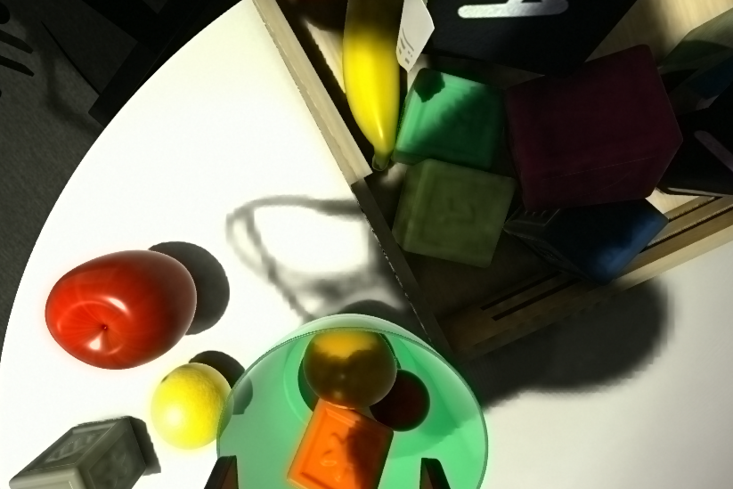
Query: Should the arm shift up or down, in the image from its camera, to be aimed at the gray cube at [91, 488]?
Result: down
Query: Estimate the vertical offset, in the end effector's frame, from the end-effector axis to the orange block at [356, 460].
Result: down 4.7 centimetres
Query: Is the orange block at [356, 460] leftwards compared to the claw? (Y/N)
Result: N
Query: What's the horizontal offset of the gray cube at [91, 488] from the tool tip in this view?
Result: left 17.4 centimetres
